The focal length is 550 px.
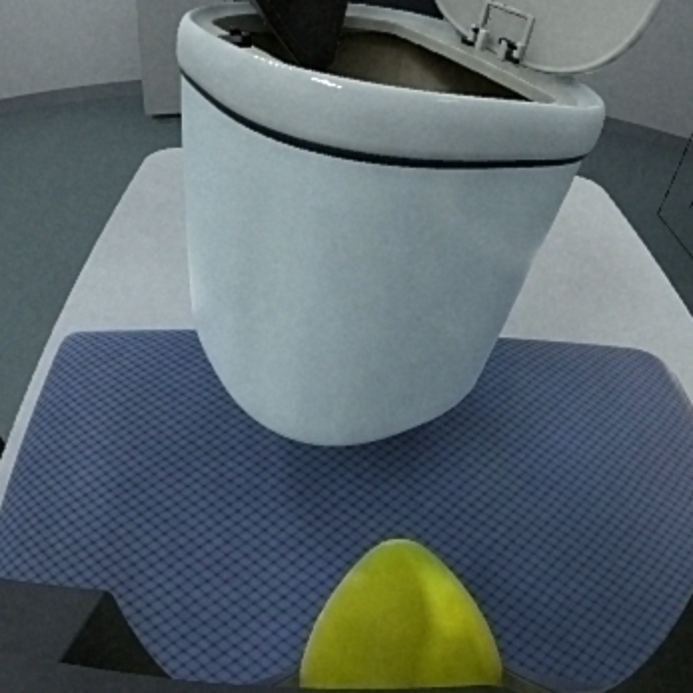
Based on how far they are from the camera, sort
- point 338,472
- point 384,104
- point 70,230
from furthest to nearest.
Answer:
point 70,230
point 338,472
point 384,104

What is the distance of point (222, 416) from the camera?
0.283 meters

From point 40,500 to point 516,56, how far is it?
28.2 cm

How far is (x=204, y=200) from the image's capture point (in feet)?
0.548

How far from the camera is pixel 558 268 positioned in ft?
1.699

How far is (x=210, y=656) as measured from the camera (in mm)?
194

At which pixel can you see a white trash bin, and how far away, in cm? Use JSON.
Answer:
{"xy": [408, 174], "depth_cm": 12.4}

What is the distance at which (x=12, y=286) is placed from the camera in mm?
1536

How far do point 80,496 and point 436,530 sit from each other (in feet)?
0.566

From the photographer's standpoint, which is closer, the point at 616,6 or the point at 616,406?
the point at 616,6

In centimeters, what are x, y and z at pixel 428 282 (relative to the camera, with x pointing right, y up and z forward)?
(2.3, 1.8, 15.2)

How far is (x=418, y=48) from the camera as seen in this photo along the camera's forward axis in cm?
21.7

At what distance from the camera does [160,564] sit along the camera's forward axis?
221mm

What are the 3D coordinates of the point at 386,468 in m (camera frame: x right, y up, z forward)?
(0.019, -0.060, 0.266)

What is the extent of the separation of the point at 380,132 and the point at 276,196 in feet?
0.107

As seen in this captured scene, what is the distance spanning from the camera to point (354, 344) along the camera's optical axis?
0.531 ft

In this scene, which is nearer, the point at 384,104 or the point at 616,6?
the point at 384,104

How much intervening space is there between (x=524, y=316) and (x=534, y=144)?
0.344 meters
